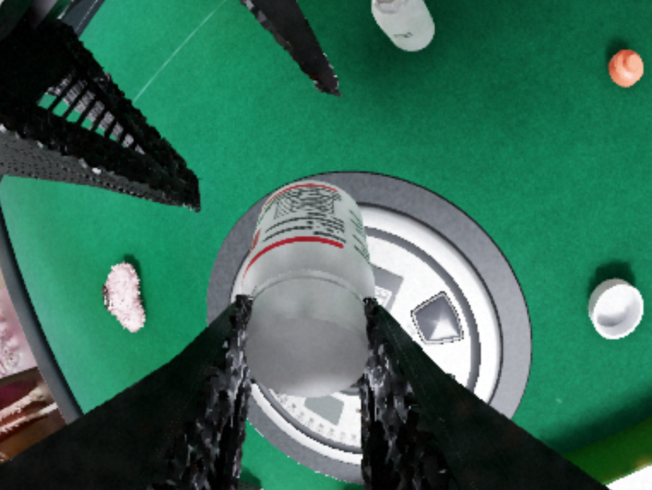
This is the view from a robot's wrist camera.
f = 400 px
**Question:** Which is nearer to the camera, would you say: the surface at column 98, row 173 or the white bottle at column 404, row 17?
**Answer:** surface at column 98, row 173

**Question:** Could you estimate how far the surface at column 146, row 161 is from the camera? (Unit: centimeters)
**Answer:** 11.1

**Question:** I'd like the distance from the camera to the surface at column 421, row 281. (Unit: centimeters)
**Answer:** 23.2

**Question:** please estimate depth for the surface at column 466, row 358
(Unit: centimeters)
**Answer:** 22.8

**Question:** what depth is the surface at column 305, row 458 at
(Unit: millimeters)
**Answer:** 291

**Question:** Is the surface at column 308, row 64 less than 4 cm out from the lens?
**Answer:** No.

